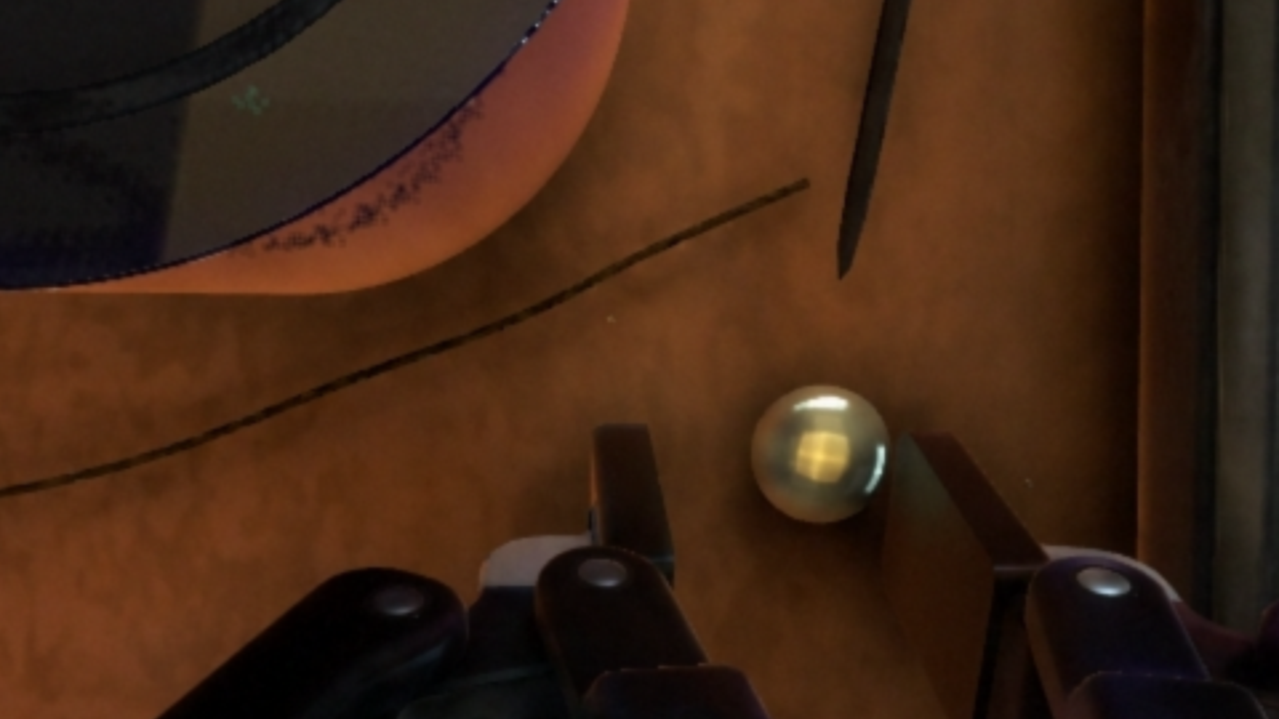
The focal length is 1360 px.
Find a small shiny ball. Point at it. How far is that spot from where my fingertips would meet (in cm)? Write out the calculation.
Where the fingertips would meet: at (763, 495), depth ≈ 17.0 cm
Small shiny ball: at (848, 448), depth ≈ 16.5 cm
Forward = object depth − fingertip depth = 16.5 − 17.0 = -0.5 cm
Right of the fingertips ≈ 0.9 cm
Down from the fingertips ≈ -0.6 cm
Distance = √(forward² + right² + down²) = √((-0.5)² + 0.9² + (-0.6)²) = 1.2 cm
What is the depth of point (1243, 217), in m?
0.15
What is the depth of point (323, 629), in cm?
11.4
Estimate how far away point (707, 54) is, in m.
0.17
